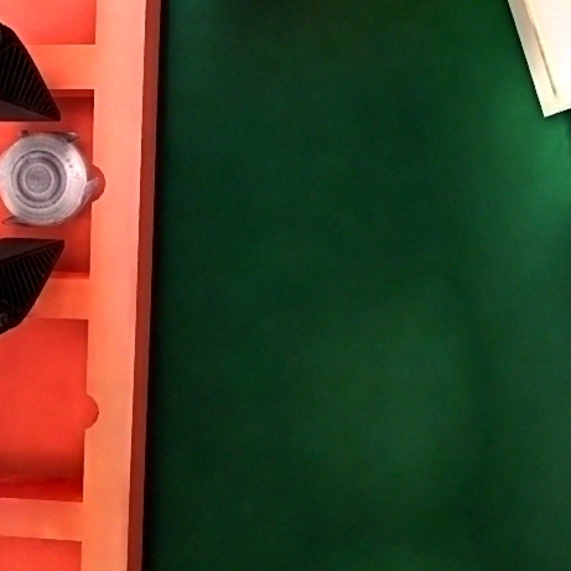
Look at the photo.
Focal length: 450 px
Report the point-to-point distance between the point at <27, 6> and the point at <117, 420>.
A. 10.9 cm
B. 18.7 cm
B. 18.7 cm
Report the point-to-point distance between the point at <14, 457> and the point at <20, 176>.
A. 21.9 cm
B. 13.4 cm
B. 13.4 cm
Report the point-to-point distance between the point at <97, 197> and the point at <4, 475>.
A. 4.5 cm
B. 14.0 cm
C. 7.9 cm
B. 14.0 cm
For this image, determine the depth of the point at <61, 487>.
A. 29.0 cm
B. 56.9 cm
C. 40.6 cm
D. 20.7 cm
D. 20.7 cm
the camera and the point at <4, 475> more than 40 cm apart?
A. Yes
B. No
B. No
